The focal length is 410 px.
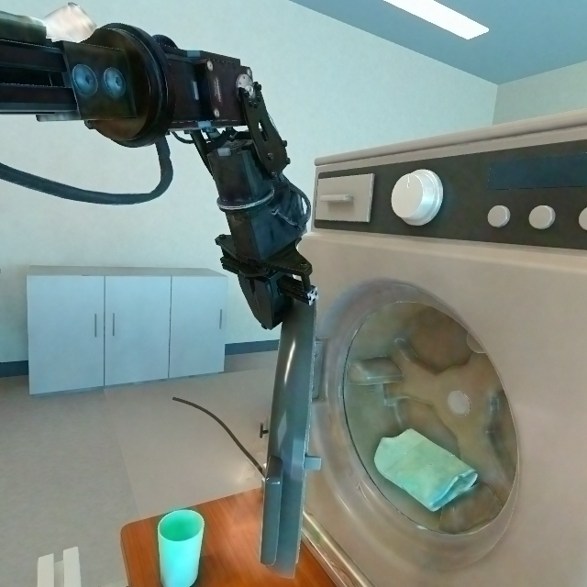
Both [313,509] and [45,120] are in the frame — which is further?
[313,509]

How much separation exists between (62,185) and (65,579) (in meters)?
0.424

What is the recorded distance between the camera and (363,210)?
43.6 cm

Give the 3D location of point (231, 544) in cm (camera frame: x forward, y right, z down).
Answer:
(50.8, -7.7, 31.3)

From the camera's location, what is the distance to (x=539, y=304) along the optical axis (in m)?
0.270

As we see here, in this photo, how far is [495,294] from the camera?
0.975 feet

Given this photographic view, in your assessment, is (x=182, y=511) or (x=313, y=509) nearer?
(x=182, y=511)

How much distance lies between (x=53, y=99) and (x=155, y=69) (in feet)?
0.152

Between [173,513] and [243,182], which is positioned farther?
[173,513]

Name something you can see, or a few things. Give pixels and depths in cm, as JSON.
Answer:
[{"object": "grey washing machine door", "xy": [277, 492], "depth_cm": 24.1}, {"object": "light turquoise folded cloth", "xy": [438, 470], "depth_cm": 42.9}, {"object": "washing machine dial", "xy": [416, 190], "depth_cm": 35.4}, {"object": "turquoise cup", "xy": [185, 555], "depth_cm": 42.9}, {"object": "grey washing machine soap drawer", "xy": [352, 194], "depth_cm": 45.1}]

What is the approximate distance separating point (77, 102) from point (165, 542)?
434 mm

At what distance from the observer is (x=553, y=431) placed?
0.264 metres

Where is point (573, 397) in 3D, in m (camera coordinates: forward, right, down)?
(0.254, 0.175, 0.065)

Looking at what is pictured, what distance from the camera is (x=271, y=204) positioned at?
0.277 meters

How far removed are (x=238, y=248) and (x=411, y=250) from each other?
16.1 cm

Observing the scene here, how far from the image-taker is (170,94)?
171mm

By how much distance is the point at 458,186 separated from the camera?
34.0cm

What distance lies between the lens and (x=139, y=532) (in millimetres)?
515
